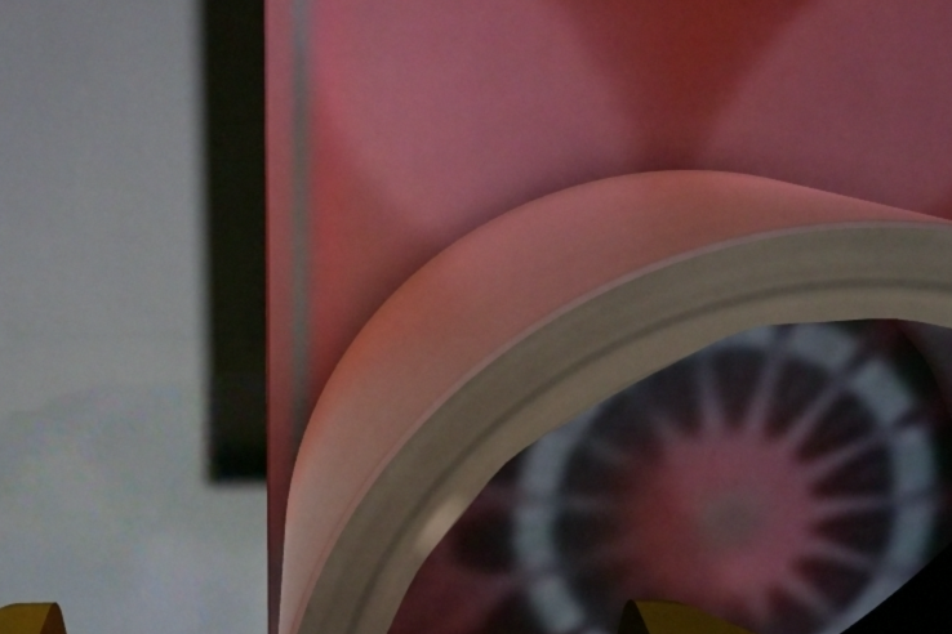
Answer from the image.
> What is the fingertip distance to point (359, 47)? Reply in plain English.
Around 6.3 centimeters, I'd say.
